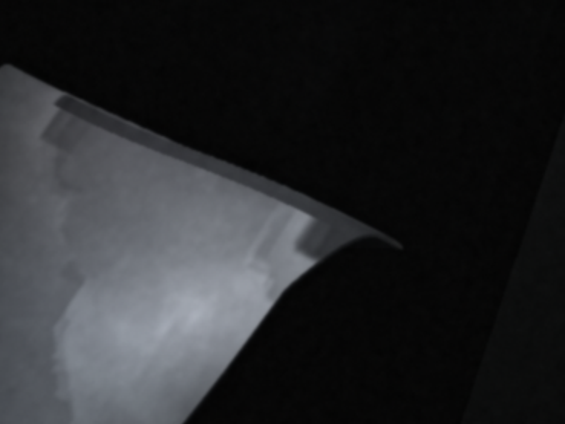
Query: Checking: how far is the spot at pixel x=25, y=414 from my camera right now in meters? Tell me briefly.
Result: Roughly 2.35 m from the viewpoint.
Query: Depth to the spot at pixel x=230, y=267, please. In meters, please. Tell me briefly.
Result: That's 2.38 m.
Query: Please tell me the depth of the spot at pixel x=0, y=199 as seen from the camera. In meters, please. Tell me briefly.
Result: I'd say 2.46 m.
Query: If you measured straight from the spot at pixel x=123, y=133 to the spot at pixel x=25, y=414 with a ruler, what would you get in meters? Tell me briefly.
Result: roughly 0.31 m
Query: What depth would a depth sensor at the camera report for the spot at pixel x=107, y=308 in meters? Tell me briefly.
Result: Close to 2.38 m.
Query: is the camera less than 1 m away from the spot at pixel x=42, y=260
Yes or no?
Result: No.
